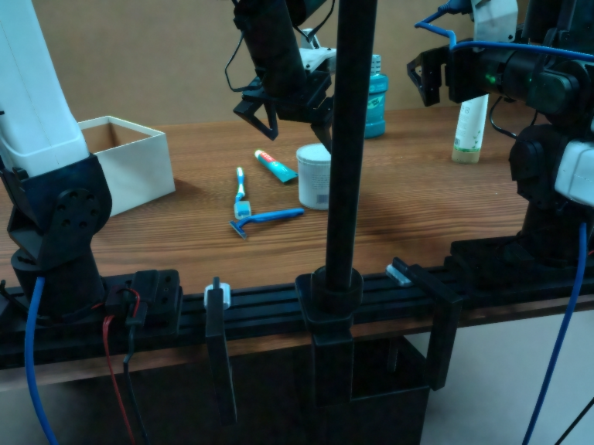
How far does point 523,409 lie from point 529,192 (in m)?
1.010

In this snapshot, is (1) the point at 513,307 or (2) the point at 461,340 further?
(2) the point at 461,340

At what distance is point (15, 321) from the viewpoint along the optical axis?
38.2cm

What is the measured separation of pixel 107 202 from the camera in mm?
366

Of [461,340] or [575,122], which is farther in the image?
[461,340]

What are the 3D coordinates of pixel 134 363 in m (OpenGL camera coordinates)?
(-0.152, -0.132, -0.395)

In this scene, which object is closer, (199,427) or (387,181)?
(387,181)

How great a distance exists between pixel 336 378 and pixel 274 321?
8.1 cm

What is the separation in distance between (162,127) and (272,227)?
1.996ft

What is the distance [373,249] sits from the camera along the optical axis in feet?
1.814

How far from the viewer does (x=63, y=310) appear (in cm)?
37.3

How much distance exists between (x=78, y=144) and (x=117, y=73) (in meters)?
0.782

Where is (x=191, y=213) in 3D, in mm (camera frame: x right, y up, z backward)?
(-164, 14, -656)

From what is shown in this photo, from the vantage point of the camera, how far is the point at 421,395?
750 millimetres

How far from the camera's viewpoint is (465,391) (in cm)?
123.0

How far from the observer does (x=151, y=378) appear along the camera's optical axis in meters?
1.300

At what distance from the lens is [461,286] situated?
454mm
